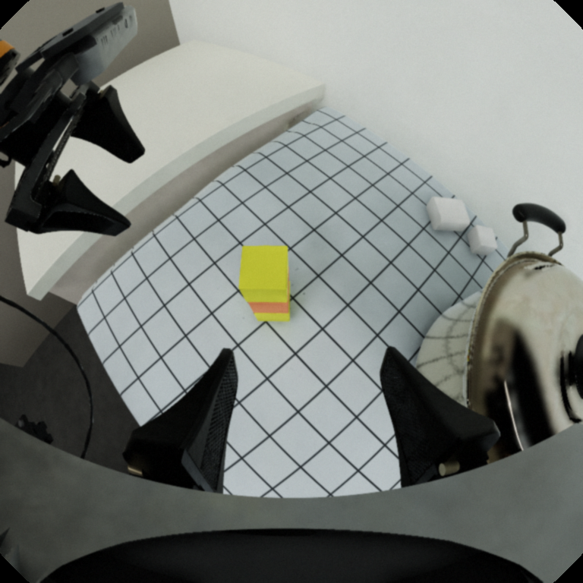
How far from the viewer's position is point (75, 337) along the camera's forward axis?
101.2 centimetres

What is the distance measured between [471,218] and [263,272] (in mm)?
334

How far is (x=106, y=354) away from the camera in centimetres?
26.9

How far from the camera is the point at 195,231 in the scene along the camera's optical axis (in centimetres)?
32.0

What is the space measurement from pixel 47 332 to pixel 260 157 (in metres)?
1.451

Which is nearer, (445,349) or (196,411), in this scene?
(196,411)

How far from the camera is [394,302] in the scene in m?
0.290

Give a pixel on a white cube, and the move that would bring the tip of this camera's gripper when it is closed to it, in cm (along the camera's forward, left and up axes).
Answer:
(485, 242), offset (15.3, -24.5, 10.0)

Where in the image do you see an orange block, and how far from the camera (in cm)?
(256, 308), 23.8 cm

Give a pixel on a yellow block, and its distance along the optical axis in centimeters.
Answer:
(269, 270), 19.5 centimeters

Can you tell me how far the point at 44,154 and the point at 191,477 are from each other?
0.182m

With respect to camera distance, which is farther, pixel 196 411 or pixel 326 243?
pixel 326 243

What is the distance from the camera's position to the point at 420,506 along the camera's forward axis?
1.2cm

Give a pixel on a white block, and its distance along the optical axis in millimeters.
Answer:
[443, 217], 297 millimeters

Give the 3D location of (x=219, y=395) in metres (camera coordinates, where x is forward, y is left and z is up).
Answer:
(0.103, 0.030, -0.043)

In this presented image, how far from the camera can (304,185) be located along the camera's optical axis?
342 millimetres

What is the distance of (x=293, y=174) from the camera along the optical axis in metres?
0.349

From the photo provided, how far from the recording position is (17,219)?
0.307 ft

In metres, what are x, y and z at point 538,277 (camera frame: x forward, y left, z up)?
(0.143, -0.185, 0.011)

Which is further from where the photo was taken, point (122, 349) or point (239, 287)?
point (122, 349)

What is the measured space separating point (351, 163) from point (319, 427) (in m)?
0.347

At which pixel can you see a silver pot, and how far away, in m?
(451, 369), 0.184 m
